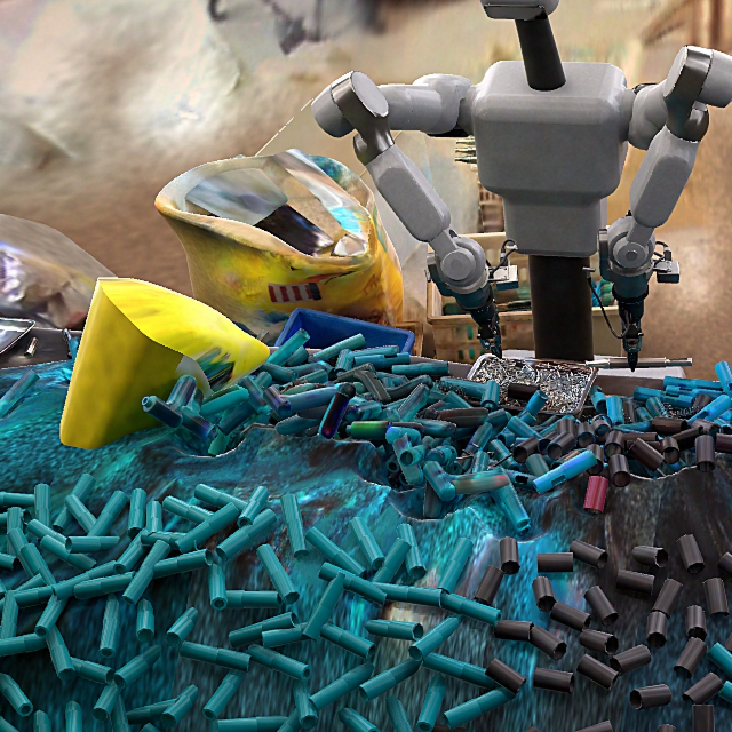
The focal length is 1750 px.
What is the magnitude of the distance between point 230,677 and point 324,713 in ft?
0.559

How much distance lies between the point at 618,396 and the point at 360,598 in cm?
74.0

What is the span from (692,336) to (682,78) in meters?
1.666

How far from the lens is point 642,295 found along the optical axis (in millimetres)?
3301

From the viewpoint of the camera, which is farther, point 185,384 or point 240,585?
point 185,384

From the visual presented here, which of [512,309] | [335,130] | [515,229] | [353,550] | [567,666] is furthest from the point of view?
[512,309]

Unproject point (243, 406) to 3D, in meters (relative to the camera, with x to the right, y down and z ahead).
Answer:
(-0.237, 0.078, 3.360)

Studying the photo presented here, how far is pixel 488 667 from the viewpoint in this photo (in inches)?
110.56

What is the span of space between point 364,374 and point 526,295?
1.151 m

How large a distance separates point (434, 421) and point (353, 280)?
88.2cm

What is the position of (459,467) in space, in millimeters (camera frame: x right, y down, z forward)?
(169, 184, 3168)

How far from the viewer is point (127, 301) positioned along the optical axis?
10.870ft

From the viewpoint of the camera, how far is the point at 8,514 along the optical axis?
3.297 meters

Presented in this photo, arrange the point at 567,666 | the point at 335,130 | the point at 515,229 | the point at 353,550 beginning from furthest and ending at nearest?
the point at 515,229
the point at 335,130
the point at 353,550
the point at 567,666

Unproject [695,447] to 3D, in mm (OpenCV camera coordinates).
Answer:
(596, 148, 3152)

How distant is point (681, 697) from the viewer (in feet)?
9.158

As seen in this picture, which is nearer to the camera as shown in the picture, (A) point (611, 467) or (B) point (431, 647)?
(B) point (431, 647)

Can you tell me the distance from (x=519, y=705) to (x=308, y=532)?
0.467 meters

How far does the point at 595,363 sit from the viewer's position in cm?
344.3

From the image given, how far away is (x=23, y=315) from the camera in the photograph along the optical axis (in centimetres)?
451.5

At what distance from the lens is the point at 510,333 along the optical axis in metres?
4.299

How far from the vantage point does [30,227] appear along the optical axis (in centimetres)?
480.8

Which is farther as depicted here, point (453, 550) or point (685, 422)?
point (685, 422)
